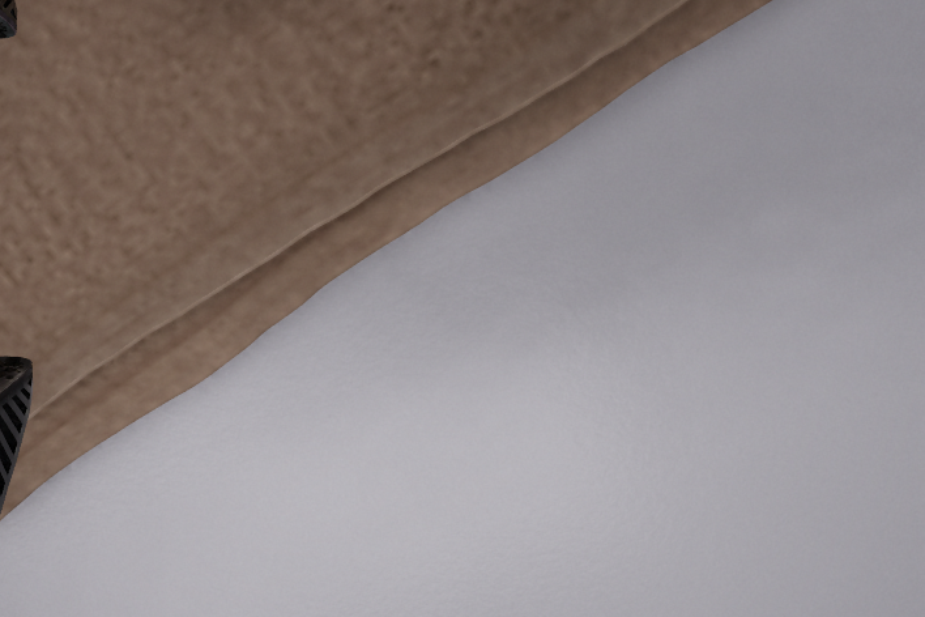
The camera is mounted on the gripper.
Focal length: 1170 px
Relative to my fingertips, how far to the side is pixel (745, 404), in centimetres?
My estimate is 14.0cm to the right.
gap between jaw tips and pixel (535, 432), in centimetres?
Pixel (535, 432) is 14.7cm away.
what correction lines the end effector up with pixel (887, 383)? horizontal and vertical
[centimetres]
17.6cm to the right and 4.6cm down.
What vertical jog, in the gripper's frame, puts the fingertips in line with pixel (745, 404), in centimetres?
It's 5.1cm down.
